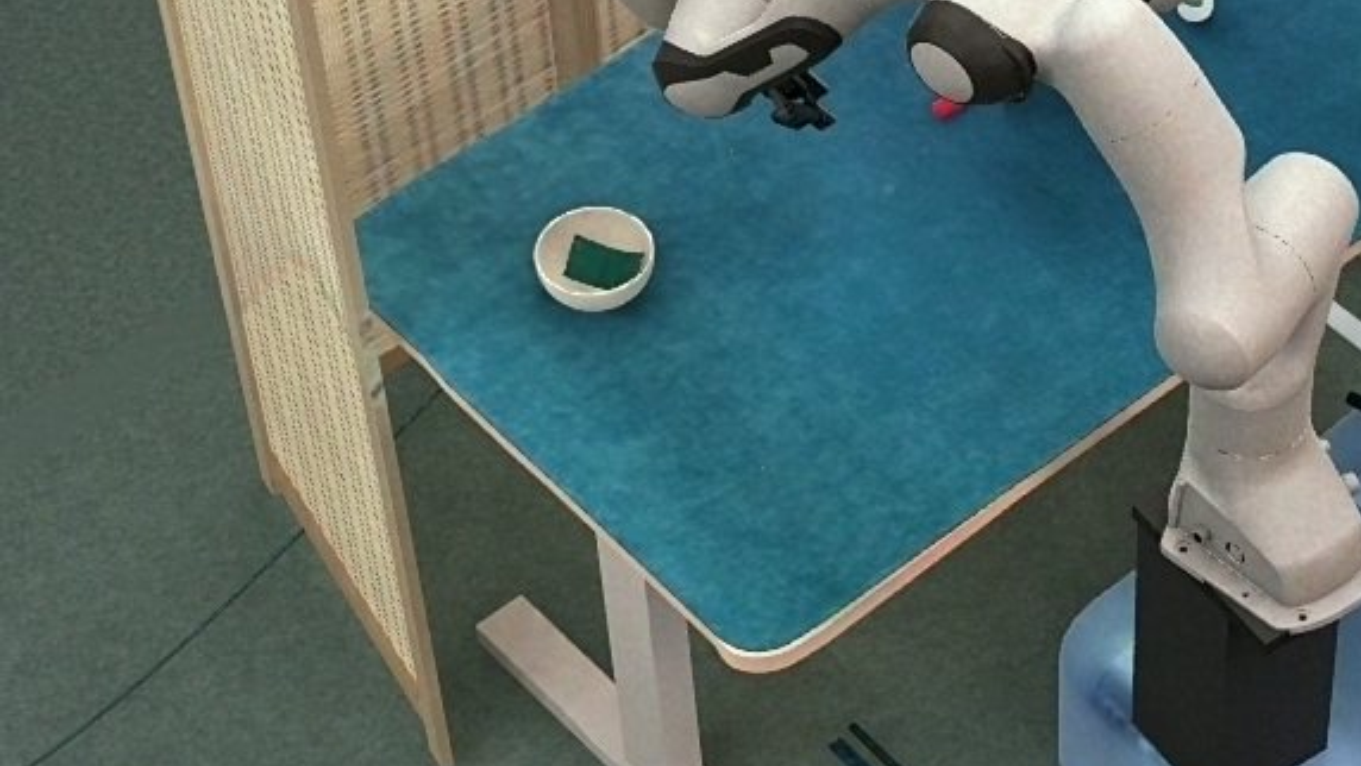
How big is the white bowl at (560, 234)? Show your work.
Physical size ≈ 12.0 cm
Opposite edges: (532, 259), (654, 259)
Apparent size = 654 - 532 = 122 px
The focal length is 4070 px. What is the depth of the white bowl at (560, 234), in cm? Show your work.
Distance = focal length · physical size / apparent size = 4070 · 12.0 / 122 = 400.3 cm
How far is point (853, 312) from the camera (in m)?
4.031
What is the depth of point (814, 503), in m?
3.874
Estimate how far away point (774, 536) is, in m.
3.850
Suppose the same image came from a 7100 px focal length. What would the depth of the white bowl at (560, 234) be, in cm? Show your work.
Distance = focal length · physical size / apparent size = 7100 · 12.0 / 122 = 698.4 cm
